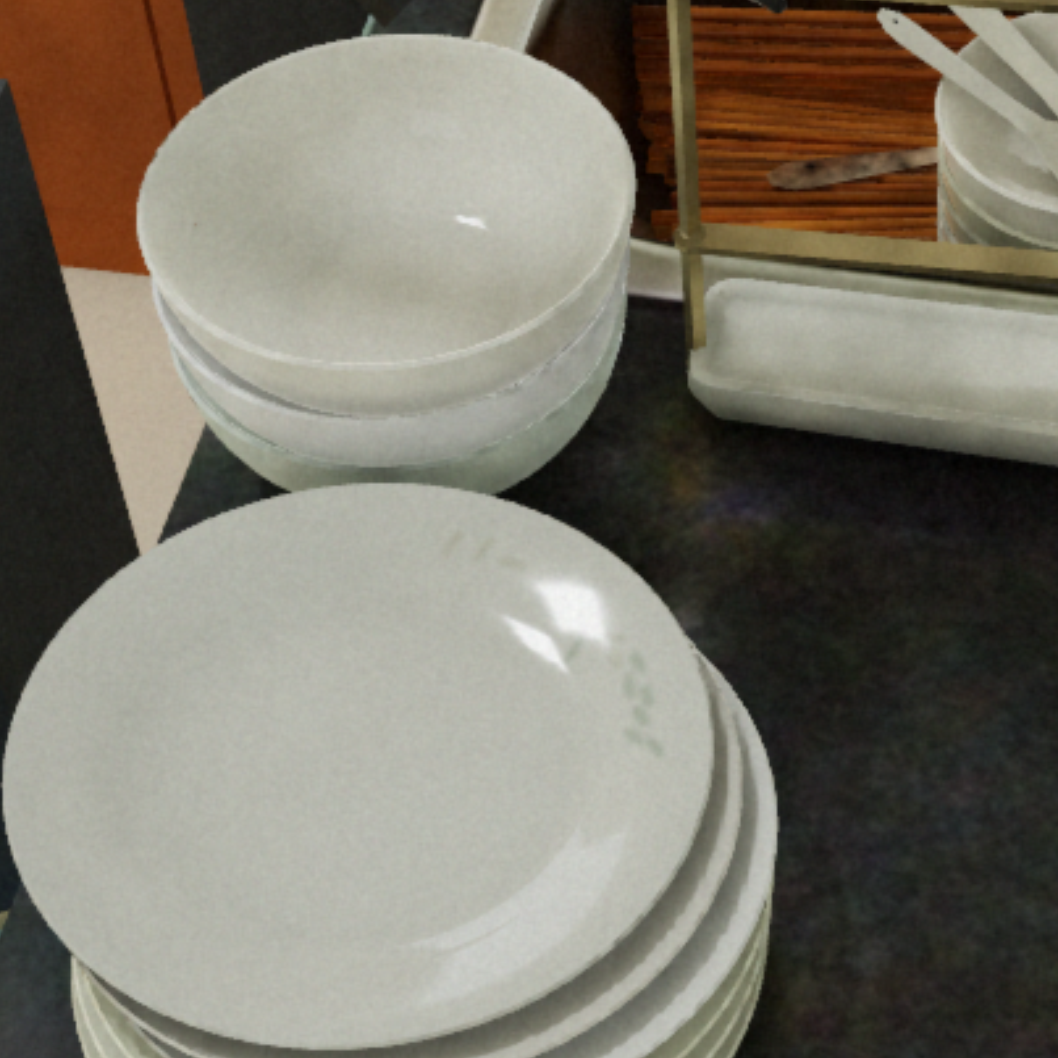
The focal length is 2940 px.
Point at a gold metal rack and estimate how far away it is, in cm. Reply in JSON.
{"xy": [909, 261], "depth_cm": 94.1}
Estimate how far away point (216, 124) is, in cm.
95.5
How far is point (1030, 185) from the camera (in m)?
1.109
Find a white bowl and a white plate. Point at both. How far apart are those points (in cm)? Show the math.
White bowl: at (368, 156), depth ≈ 98.5 cm
White plate: at (332, 815), depth ≈ 83.4 cm
Gap across the image ≈ 21.5 cm
Depth gap = 98.5 − 83.4 = 15.1 cm
Straight-line distance = √(gap across the image² + depth gap²) = √(21.5² + 15.1²) = 26.3 cm
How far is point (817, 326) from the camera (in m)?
0.998
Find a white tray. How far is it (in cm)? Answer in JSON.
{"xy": [1030, 416], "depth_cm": 97.1}
